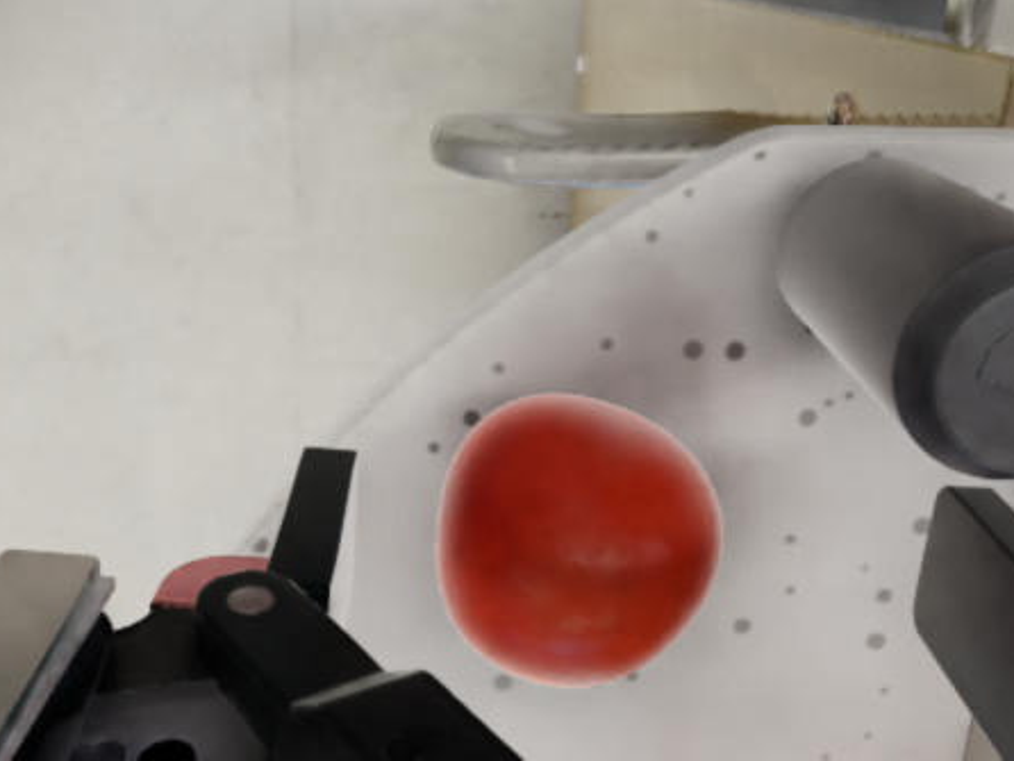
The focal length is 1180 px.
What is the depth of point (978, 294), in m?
0.122
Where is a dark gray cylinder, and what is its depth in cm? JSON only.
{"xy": [965, 280], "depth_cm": 12.3}
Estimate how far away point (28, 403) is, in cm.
79.7
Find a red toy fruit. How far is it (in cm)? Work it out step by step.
Position in the image: (596, 539)
Edges: (529, 681), (620, 407)
Apparent size = √((620 - 529)² + (681 - 407)²) = 289 px
Real size ≈ 4.1 cm
Distance = focal length · real size / apparent size = 1180 · 4.1 / 289 = 16.7 cm
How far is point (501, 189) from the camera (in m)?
0.740
